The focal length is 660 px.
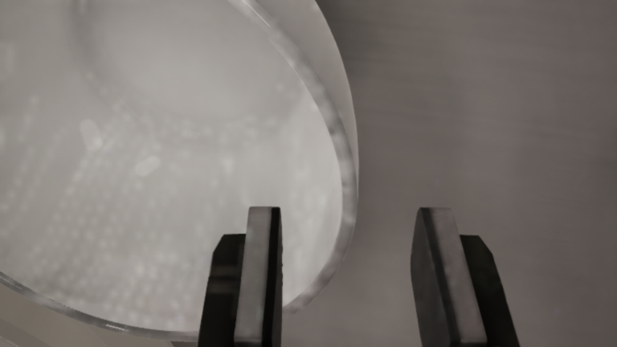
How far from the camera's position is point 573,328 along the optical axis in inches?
10.69

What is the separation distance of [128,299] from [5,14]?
0.306 ft

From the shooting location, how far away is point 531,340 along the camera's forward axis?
0.281 m

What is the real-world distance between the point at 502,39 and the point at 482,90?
19 mm

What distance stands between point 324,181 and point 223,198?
0.052 metres

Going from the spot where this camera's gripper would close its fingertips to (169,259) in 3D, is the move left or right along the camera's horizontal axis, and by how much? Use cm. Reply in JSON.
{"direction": "left", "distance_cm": 5.4}

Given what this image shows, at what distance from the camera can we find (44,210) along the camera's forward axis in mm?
215

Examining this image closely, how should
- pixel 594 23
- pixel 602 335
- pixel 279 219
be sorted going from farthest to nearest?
1. pixel 602 335
2. pixel 594 23
3. pixel 279 219

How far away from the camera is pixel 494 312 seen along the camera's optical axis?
12.1cm

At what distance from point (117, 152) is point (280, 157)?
5.9 cm

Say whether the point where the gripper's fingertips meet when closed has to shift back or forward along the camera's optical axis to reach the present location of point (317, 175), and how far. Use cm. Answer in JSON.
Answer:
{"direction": "forward", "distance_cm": 4.6}

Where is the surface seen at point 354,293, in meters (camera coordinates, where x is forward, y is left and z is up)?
(0.286, -0.020, -0.052)

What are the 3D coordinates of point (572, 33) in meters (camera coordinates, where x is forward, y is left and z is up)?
(0.195, -0.077, 0.041)

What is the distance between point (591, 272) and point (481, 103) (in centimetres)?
8.6

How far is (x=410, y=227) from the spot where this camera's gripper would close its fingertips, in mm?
112

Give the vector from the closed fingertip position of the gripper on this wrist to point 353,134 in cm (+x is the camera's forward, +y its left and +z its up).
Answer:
(0.2, -0.1, 2.2)

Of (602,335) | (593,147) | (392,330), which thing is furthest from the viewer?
(392,330)

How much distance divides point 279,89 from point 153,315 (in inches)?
3.27

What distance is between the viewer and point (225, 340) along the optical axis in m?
0.117

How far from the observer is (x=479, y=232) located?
0.821ft

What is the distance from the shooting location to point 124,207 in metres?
0.227

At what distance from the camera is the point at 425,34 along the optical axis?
20.5 cm

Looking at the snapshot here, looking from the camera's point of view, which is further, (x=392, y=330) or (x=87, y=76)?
(x=392, y=330)

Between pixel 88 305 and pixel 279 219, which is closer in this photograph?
pixel 279 219

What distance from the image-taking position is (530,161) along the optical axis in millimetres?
225

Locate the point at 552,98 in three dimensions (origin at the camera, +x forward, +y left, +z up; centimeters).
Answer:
(20.9, -7.7, 2.4)

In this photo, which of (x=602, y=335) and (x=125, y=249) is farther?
(x=602, y=335)
